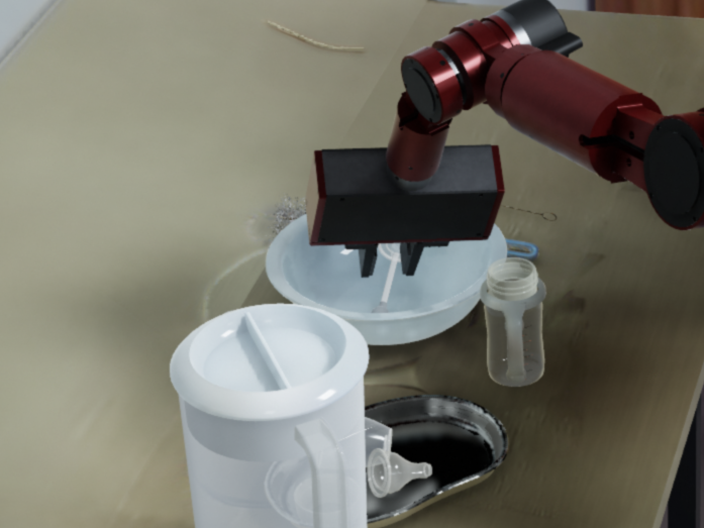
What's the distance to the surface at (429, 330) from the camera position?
1.99 meters.

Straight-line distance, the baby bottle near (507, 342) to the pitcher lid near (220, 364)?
0.34 meters.

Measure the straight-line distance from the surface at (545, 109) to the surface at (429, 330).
0.34 meters.

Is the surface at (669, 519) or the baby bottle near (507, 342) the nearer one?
The baby bottle near (507, 342).

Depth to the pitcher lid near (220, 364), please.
1.65 meters.

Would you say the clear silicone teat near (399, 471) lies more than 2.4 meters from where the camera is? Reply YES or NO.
NO.

